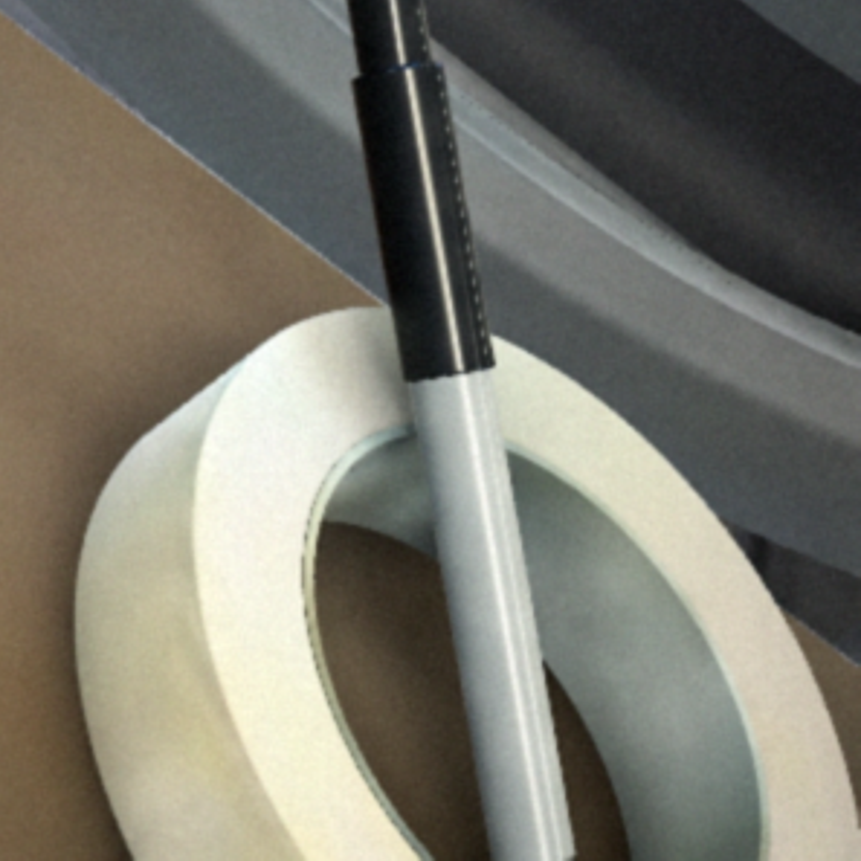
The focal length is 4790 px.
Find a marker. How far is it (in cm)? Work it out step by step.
Pixel: (485, 633)
Edges: (452, 627), (533, 613)
Size in pixels = √((533 - 452)² + (627 - 613)²) = 82 px
Real size ≈ 1.0 cm
Distance from the camera = focal length · real size / size in pixels = 4790 · 1.0 / 82 = 58.4 cm
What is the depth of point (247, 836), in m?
0.57
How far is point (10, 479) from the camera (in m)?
0.60
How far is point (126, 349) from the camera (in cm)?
62.9
